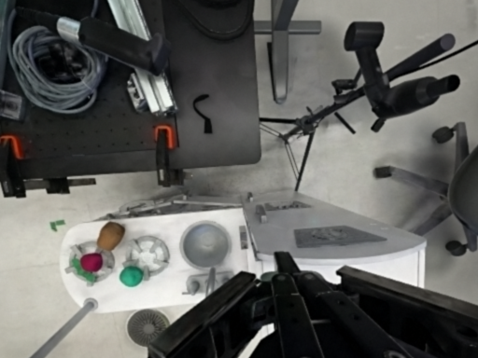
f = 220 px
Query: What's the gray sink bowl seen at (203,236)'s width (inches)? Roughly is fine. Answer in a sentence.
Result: Measured across, the gray sink bowl seen at (203,236) comes to 6 inches.
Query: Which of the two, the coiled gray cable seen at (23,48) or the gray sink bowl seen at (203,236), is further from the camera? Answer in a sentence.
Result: Of the coiled gray cable seen at (23,48) and the gray sink bowl seen at (203,236), the camera is farther from the gray sink bowl.
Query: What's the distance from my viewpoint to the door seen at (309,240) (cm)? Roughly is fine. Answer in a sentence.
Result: The depth of the door seen at (309,240) is 35 centimeters.
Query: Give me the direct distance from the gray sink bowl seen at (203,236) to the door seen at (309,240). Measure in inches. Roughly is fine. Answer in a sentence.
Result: Measured point to point, the gray sink bowl seen at (203,236) and the door seen at (309,240) are 19 inches apart.
